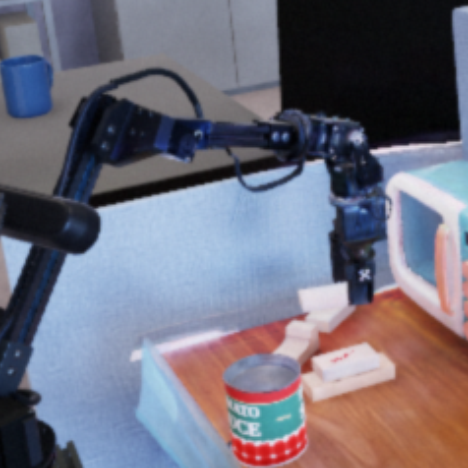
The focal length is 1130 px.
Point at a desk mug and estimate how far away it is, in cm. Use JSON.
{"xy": [36, 81], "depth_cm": 197.7}
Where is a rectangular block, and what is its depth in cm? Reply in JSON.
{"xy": [327, 293], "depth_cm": 125.6}
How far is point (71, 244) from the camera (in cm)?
62.8
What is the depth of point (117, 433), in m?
1.383
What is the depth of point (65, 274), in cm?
132.4
